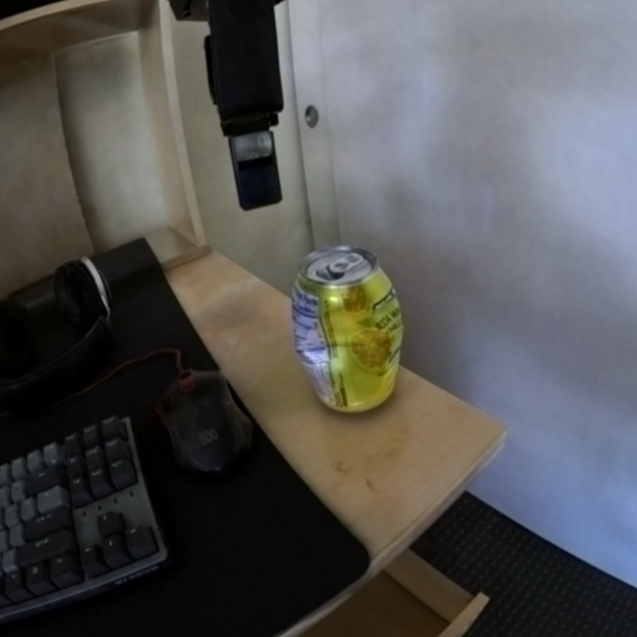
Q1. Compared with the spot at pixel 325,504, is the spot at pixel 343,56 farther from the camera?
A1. Yes

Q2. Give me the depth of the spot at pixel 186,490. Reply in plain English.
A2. From the lens, the spot at pixel 186,490 is about 25.0 centimeters away.

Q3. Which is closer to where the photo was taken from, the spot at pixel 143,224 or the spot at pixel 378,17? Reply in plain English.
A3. Comparing the spot at pixel 143,224 and the spot at pixel 378,17, the smaller distance from the camera belongs to the spot at pixel 378,17.

